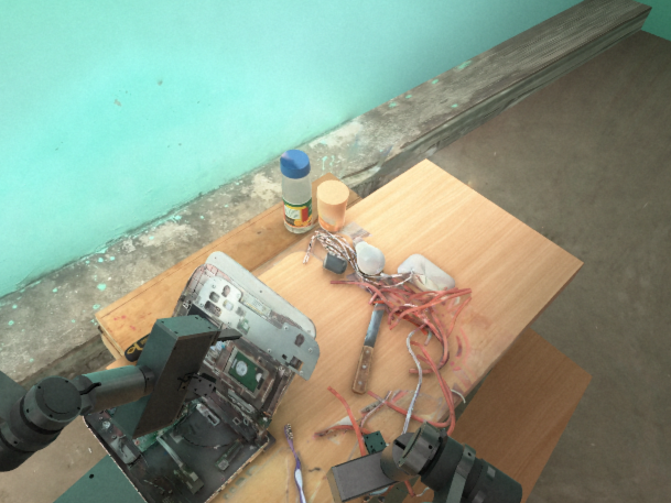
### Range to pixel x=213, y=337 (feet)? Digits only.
2.5

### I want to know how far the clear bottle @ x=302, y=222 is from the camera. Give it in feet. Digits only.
5.2

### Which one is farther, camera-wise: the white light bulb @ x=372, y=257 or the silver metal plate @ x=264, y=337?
white light bulb

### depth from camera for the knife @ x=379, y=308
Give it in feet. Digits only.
3.5

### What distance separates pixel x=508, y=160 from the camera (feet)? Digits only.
8.1

